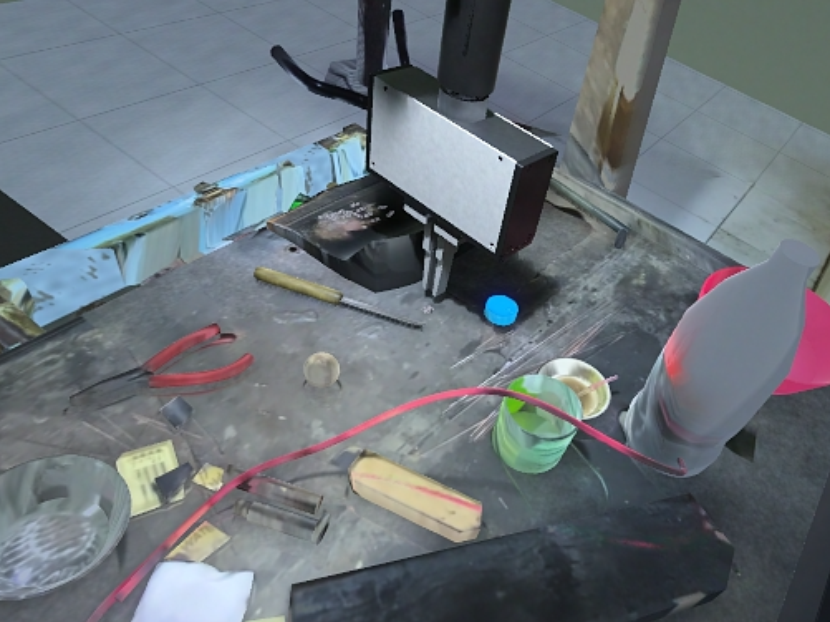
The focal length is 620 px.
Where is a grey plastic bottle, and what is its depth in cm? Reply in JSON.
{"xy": [694, 393], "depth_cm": 43.4}
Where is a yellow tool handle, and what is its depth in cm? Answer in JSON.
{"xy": [277, 279], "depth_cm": 54.8}
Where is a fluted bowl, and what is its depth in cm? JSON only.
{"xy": [80, 505], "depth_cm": 39.0}
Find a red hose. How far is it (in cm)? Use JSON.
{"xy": [171, 539], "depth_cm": 38.6}
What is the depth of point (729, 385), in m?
0.415
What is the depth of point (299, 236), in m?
0.587
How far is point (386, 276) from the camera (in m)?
0.572
